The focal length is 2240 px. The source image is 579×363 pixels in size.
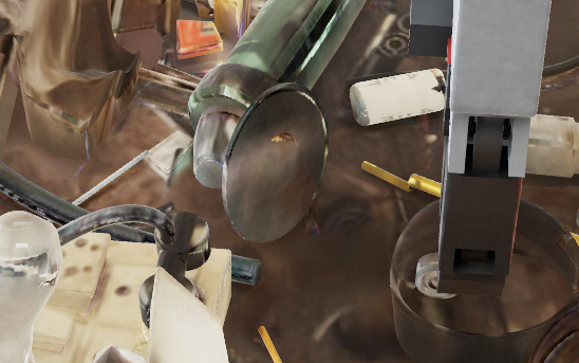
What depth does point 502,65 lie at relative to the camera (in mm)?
1140

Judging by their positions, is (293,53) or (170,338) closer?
(170,338)

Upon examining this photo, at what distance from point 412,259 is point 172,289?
0.662ft

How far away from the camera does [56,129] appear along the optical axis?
146.5 cm

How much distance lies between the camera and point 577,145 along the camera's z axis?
143.6 cm

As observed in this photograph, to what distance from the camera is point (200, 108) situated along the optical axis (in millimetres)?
1442

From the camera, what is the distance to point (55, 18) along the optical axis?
1.492m

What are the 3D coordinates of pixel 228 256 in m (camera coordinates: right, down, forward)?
(-0.037, 0.045, 1.355)

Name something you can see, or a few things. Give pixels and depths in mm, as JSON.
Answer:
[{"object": "white capacitor", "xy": [377, 107], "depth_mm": 1477}, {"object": "black rubber hose", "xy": [50, 204], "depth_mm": 1427}, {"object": "green angle grinder", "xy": [265, 173], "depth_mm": 1389}, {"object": "dark brown ring", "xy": [533, 361], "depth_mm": 1330}]

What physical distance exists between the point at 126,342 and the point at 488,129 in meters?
0.261

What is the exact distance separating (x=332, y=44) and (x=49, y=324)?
1.020 ft

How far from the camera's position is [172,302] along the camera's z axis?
123.6 centimetres

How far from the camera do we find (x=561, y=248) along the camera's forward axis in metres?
1.387

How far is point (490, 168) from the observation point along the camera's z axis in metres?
1.209

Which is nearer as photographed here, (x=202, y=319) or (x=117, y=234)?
(x=202, y=319)

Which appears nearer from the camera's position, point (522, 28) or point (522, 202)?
point (522, 28)

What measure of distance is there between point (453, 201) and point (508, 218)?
33mm

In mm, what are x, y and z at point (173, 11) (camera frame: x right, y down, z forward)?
(-80, -118, 1562)
